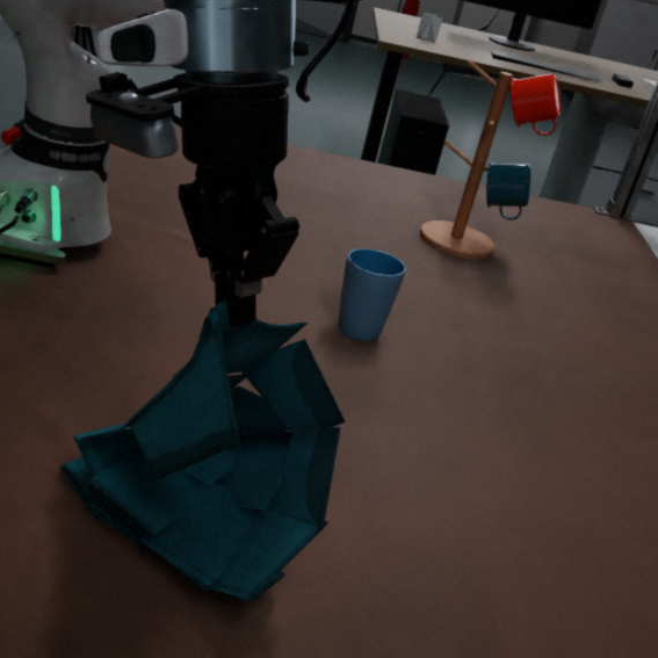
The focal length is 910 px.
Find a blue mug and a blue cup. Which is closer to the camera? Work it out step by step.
Blue mug: at (511, 182), depth ≈ 150.5 cm
Blue cup: at (361, 295), depth ≈ 118.0 cm
Compare the depths: 118.0 < 150.5
Closer to the camera: blue cup
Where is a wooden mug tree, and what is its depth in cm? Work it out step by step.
Position in the image: (438, 239)
Endpoints: (452, 256), (504, 72)
Size in the image = √((504 − 452)² + (256 − 72)²) = 191 px
Real size ≈ 30.8 cm
Depth = focal length × real size ÷ size in the image = 910 × 30.8 ÷ 191 = 146.7 cm
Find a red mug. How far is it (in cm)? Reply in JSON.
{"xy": [530, 98], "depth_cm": 143.5}
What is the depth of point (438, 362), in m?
1.209
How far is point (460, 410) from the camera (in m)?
1.115
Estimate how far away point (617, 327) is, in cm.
143.1
